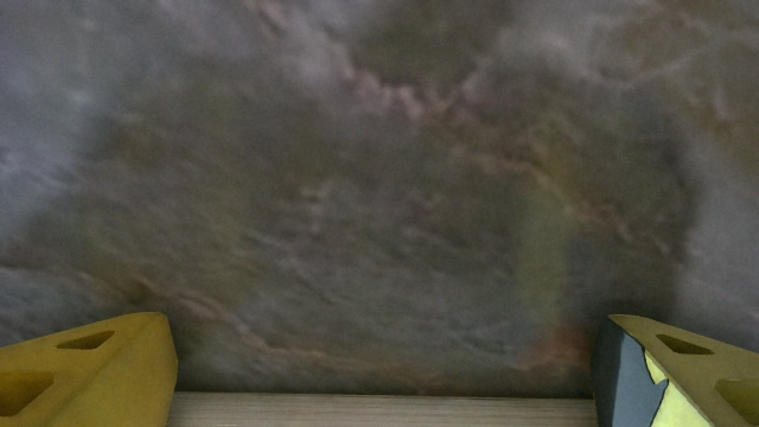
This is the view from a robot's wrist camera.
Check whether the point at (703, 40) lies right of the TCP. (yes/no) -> Yes
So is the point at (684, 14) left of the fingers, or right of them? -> right
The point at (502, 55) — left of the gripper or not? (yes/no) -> No
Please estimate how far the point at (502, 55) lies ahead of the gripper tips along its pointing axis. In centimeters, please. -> Around 0.5 cm forward.
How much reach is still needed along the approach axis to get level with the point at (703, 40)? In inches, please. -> Roughly 0.2 in.
